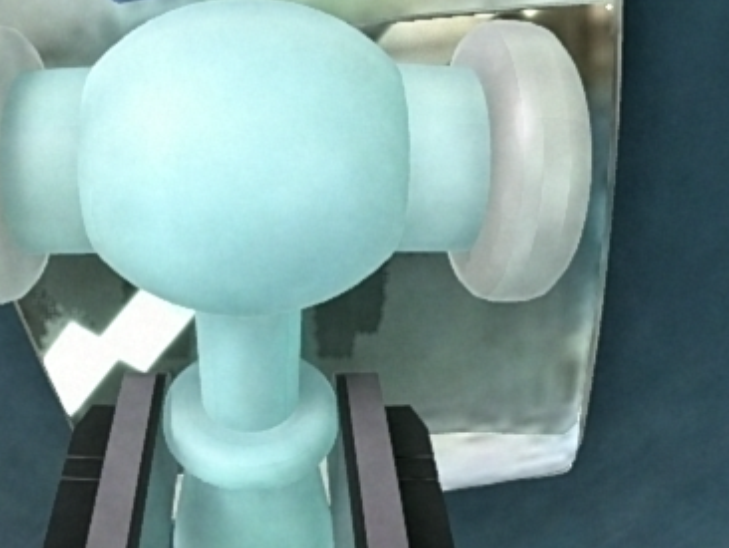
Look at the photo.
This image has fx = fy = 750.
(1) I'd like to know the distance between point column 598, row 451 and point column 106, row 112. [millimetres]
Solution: 153
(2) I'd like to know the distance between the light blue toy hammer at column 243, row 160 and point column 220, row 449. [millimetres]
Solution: 48
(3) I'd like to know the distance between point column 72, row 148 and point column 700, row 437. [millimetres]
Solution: 173
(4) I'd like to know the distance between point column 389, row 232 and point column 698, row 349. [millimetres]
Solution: 118
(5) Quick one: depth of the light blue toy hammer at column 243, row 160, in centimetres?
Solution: 6.7
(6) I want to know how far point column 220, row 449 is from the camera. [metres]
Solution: 0.099
